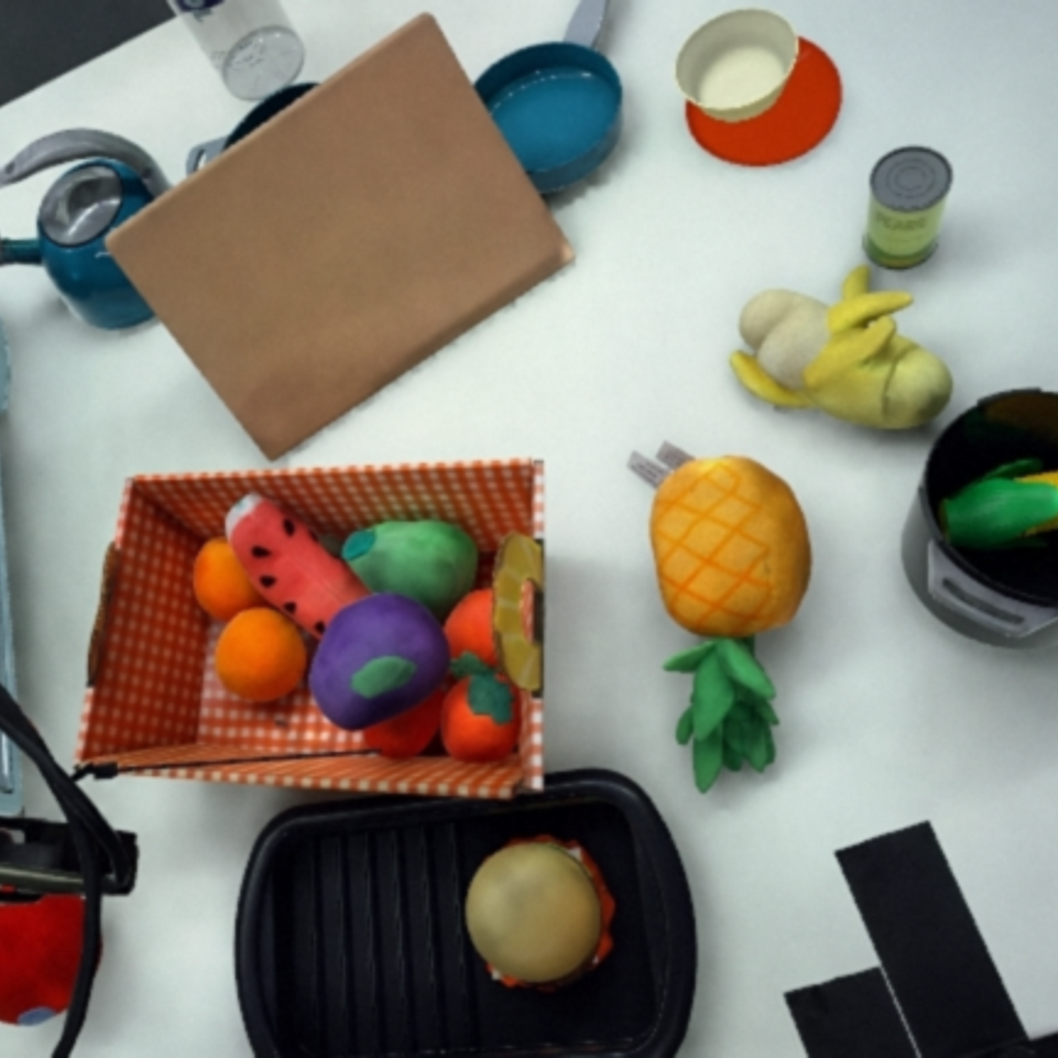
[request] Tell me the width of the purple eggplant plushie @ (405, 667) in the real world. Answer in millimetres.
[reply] Somewhere near 79mm.
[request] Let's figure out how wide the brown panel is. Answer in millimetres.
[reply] The brown panel: about 250mm.
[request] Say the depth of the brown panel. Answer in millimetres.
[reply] It's about 704mm away.
